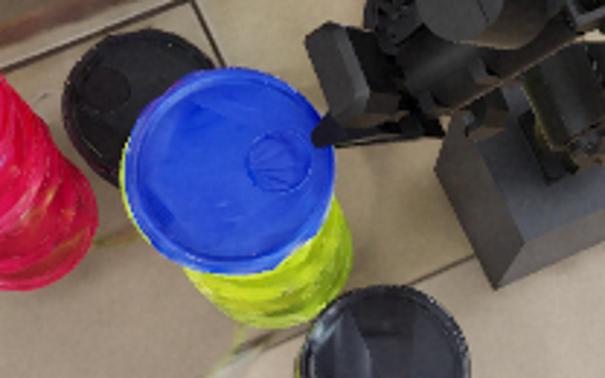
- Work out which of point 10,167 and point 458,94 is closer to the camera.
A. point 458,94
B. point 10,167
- A
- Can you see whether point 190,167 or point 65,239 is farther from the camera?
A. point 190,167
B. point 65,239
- B
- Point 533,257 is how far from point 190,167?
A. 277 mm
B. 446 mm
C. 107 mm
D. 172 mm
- B
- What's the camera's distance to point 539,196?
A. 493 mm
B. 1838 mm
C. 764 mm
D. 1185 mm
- D
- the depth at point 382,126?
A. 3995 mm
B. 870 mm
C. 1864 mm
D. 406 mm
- B
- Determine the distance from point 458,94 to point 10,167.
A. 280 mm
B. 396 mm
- B
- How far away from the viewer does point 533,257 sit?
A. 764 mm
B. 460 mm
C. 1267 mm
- C
